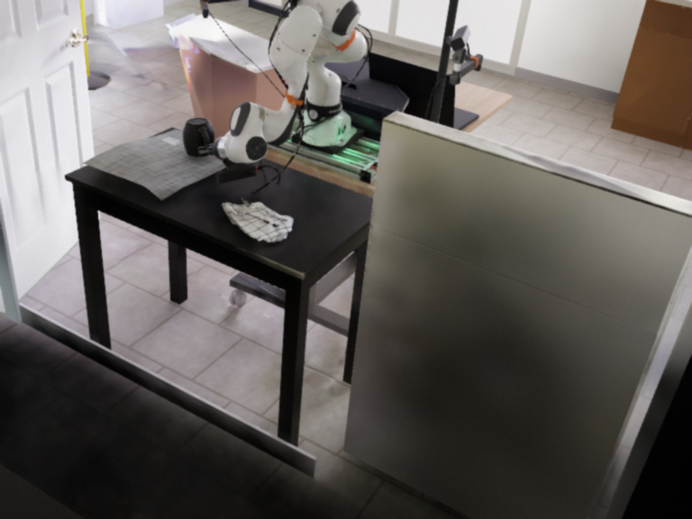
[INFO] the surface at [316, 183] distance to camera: 2.5 m.
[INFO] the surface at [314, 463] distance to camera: 2.4 m.
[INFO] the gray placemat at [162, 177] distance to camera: 2.4 m.
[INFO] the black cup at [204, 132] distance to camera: 2.5 m.
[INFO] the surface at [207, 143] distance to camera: 2.5 m.
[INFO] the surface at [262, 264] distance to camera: 2.2 m.
